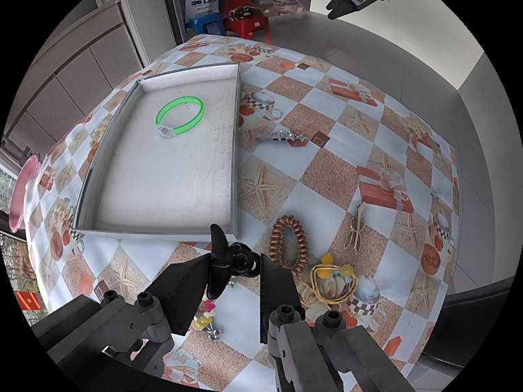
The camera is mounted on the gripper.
In this camera frame, is the yellow hair tie located at (325,267) above or below where the gripper is pointing, i.e. should it move up or down?
A: down B: up
A
Operator question: how far should I jog the arm left/right and up/down to center on the grey green tray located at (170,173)?
A: 0.099 metres right, 0.056 metres up B: 0.099 metres right, 0.056 metres down C: 0.099 metres left, 0.056 metres up D: 0.099 metres left, 0.056 metres down
C
How much more must the gripper move forward for its fingers to be level with the silver star hair clip located at (294,137)?
A: 0.279 metres B: 0.028 metres C: 0.060 metres D: 0.129 metres
D
does the tool need to go right to center on the yellow hair tie located at (325,267)
A: No B: Yes
B
How far in front of the end effector tip, along its axis, is the yellow hair tie located at (325,267)?
A: 0.055 metres B: 0.117 metres
A
